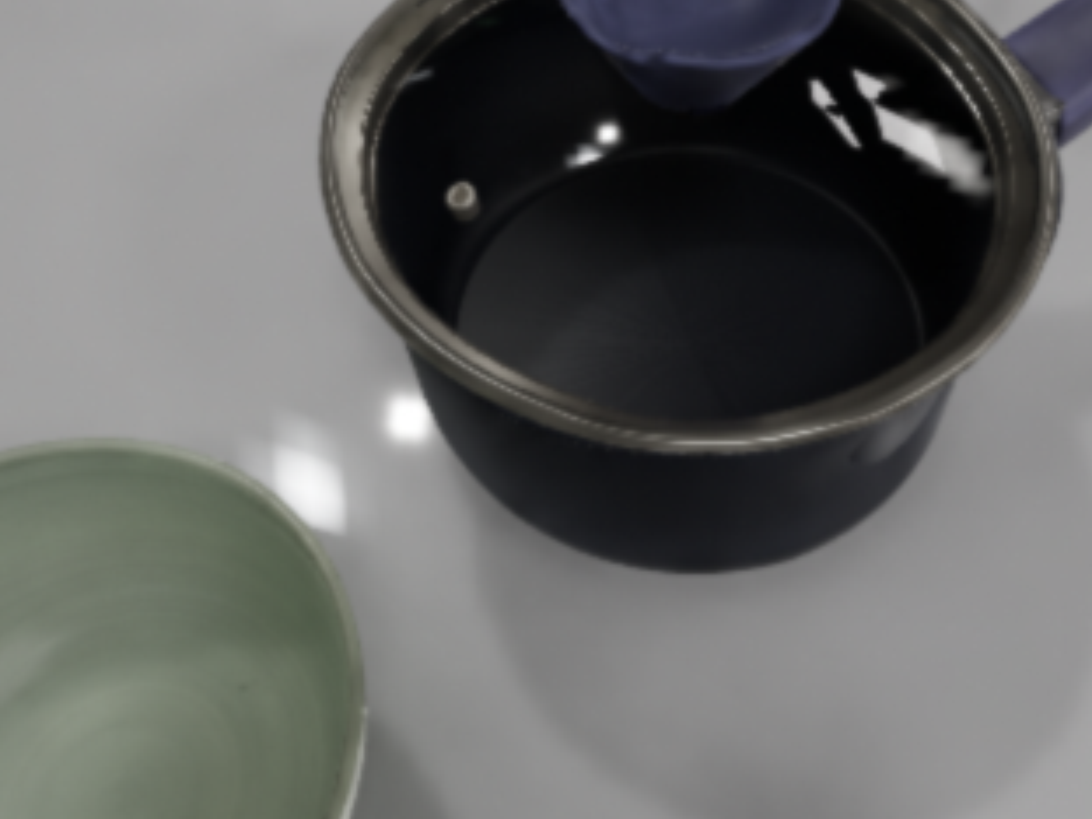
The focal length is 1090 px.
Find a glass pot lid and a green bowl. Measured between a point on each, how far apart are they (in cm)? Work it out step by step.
Glass pot lid: at (568, 89), depth ≈ 23.3 cm
Green bowl: at (96, 813), depth ≈ 24.9 cm
Difference in the image plane ≈ 19.5 cm
Depth difference = 24.9 - 23.3 = 1.6 cm
Total distance = sqrt(difference in the image plane^2 + depth difference^2) = sqrt(19.5^2 + 1.6^2) = 19.6 cm
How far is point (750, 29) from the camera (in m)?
0.222
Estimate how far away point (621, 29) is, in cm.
21.5
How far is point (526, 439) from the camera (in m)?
0.237
